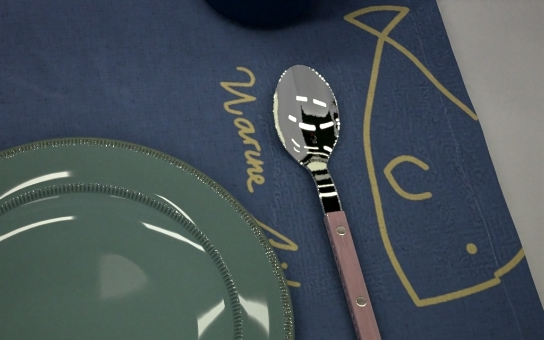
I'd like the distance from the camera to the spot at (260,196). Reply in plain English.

From the viewpoint of this photo, the spot at (260,196) is 69.7 centimeters away.

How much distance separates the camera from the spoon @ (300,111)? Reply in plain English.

From where the picture was taken, the spoon @ (300,111) is about 72.4 centimeters away.

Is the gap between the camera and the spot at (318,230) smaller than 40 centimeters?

No.

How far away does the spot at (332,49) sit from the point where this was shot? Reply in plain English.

The estimated depth of the spot at (332,49) from the camera is 76.4 centimeters.

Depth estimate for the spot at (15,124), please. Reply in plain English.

The spot at (15,124) has a depth from the camera of 68.7 centimeters.

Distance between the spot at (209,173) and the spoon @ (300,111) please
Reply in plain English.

In the real scene, the spot at (209,173) and the spoon @ (300,111) are separated by 7.3 centimeters, point to point.

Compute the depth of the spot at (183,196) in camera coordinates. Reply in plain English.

In camera coordinates, the spot at (183,196) has a depth of 66.5 centimeters.

